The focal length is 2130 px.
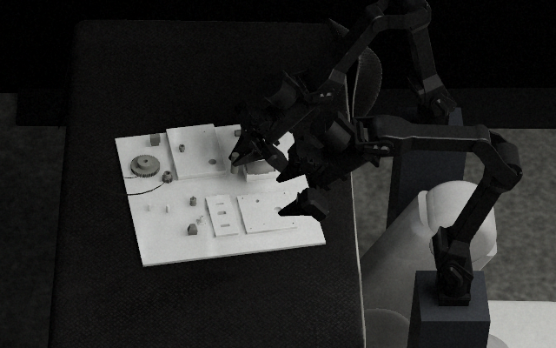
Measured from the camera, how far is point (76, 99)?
4705mm

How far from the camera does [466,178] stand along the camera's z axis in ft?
18.74

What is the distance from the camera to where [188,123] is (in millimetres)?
4665

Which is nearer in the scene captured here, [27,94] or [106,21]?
[106,21]

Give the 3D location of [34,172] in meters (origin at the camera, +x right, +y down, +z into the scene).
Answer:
(-0.650, -0.003, 5.669)

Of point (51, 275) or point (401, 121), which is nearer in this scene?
point (401, 121)

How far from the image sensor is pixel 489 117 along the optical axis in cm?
586.4

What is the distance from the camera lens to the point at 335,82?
4408mm

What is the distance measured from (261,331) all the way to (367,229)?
4.485ft

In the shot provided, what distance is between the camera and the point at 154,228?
4.42 metres

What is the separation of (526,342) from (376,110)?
3.587 ft

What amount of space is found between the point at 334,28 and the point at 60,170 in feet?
3.60

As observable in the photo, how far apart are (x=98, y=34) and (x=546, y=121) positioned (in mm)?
1528

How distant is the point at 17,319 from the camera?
5.29 meters

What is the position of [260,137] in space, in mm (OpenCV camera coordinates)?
(-37, -75, 4447)

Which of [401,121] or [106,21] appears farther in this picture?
[106,21]

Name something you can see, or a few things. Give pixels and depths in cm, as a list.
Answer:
- large gray gear (139, 163): 452.8 cm

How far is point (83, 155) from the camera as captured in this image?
457.9cm
